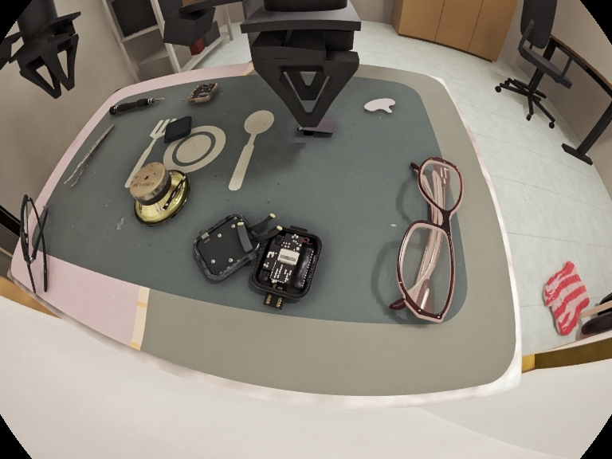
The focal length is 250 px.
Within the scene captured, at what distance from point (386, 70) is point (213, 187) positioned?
0.29 m

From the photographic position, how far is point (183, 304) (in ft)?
0.49

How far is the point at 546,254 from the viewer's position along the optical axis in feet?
2.43

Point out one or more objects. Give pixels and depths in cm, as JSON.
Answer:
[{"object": "black eyeglasses", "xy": [29, 259], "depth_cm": 12.5}, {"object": "red eyeglasses", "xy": [435, 261], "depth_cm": 13.8}, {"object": "round gold component", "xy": [151, 190], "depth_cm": 16.1}]

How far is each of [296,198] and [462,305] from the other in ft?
0.47

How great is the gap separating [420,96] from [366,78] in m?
0.07

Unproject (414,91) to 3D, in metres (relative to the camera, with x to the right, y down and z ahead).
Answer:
(0.141, -0.179, 0.262)

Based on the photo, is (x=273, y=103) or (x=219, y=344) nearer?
(x=219, y=344)

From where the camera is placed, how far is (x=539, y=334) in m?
0.59

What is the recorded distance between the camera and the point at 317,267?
159 millimetres

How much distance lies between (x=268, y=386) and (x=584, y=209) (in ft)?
6.47

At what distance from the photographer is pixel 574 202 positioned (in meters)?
0.87

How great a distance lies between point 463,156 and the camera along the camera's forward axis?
8.11 inches

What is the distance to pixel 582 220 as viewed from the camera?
811 millimetres

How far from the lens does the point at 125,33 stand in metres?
0.94

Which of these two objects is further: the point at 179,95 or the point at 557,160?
the point at 557,160

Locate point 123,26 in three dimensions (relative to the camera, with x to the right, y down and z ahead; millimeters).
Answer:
(-1195, -1331, 896)

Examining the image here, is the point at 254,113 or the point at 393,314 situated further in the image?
the point at 254,113
